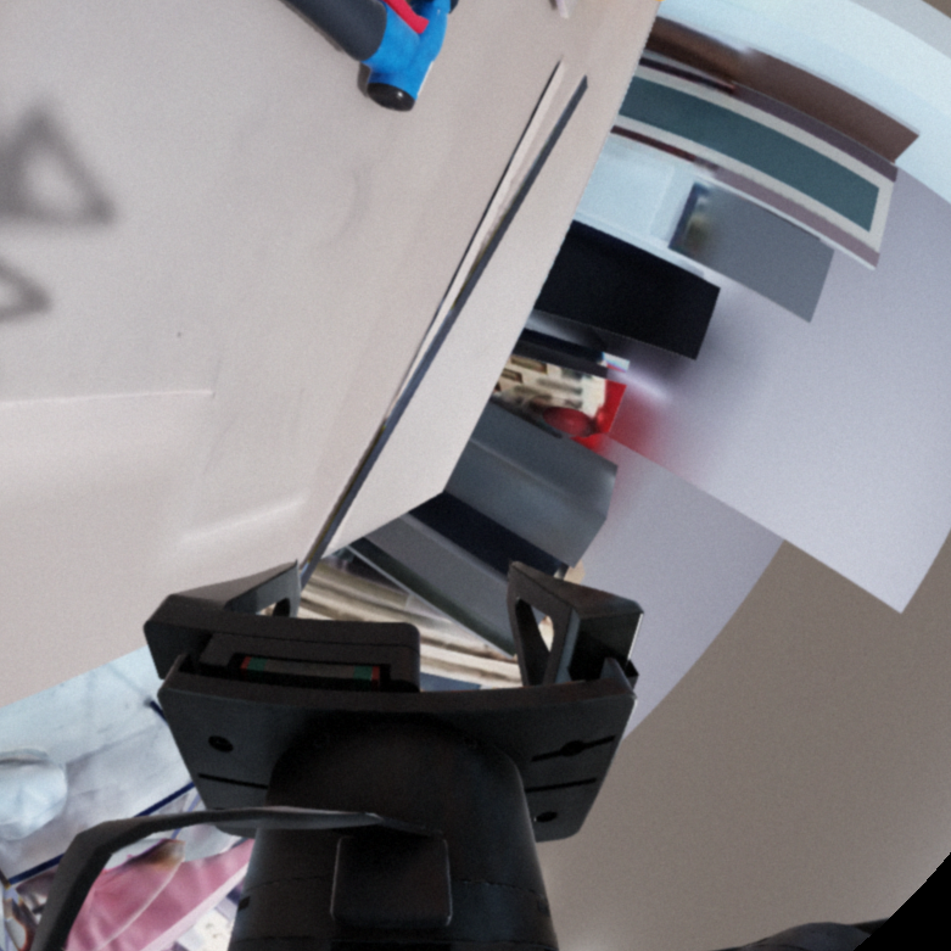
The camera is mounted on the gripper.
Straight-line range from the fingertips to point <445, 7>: 42.0 centimetres.
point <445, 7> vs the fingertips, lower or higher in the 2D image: Higher.
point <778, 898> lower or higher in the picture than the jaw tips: Lower.
